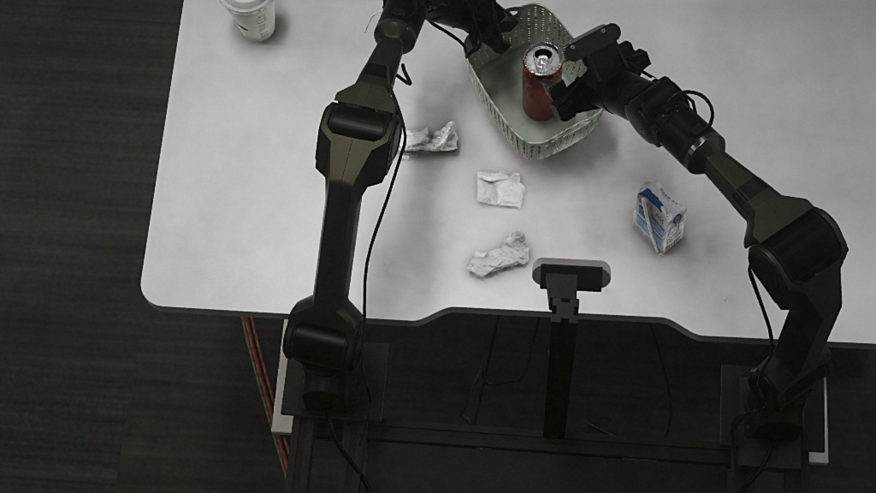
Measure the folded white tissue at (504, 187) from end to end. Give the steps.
Actual span ≈ 7.0 cm
Edge pixels: (477, 184), (524, 190)
Span in the image = √((524 - 477)² + (190 - 184)²) = 47 px
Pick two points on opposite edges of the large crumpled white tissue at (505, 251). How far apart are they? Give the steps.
Actual span ≈ 9.2 cm
Edge pixels: (467, 263), (527, 245)
Span in the image = √((527 - 467)² + (263 - 245)²) = 63 px
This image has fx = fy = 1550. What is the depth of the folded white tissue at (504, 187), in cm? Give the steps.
Distance from the camera = focal length · actual span / span in the image = 1550 · 7.0 / 47 = 230.9 cm
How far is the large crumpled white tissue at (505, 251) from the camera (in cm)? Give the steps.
Distance from the camera = focal length · actual span / span in the image = 1550 · 9.2 / 63 = 226.3 cm
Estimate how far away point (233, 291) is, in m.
2.262
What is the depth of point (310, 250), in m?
2.281
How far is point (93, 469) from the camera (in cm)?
293.8
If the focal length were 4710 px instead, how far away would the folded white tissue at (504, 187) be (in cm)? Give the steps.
Distance from the camera = focal length · actual span / span in the image = 4710 · 7.0 / 47 = 701.5 cm
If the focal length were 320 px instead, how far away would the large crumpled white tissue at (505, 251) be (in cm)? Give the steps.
Distance from the camera = focal length · actual span / span in the image = 320 · 9.2 / 63 = 46.7 cm
